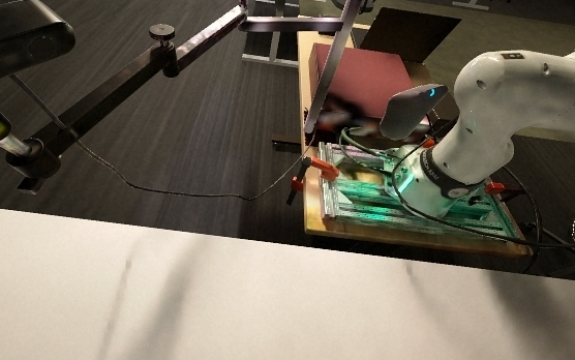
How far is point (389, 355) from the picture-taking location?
44.2cm

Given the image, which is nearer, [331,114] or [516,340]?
[516,340]

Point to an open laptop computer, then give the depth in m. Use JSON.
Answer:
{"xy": [405, 25], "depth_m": 1.062}

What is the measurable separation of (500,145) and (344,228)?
35.3 cm

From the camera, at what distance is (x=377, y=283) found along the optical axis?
0.501m

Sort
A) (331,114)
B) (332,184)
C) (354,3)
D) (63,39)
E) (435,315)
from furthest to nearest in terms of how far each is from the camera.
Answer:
(331,114)
(332,184)
(354,3)
(435,315)
(63,39)

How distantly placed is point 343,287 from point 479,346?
0.224m

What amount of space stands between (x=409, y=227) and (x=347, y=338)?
37.9 centimetres

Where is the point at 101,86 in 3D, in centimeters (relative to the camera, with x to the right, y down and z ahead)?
(-21.8, -11.0, 26.5)

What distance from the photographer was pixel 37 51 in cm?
16.3

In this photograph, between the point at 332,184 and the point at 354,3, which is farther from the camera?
the point at 332,184

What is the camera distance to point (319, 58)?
37.91 inches

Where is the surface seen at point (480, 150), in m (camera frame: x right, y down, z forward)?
(0.348, -0.059, 0.521)

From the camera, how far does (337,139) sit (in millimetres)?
840

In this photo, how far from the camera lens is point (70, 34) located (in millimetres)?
177

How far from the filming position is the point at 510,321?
1.701 ft

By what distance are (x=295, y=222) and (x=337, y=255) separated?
1.217 m

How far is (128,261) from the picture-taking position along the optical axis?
42.1 cm
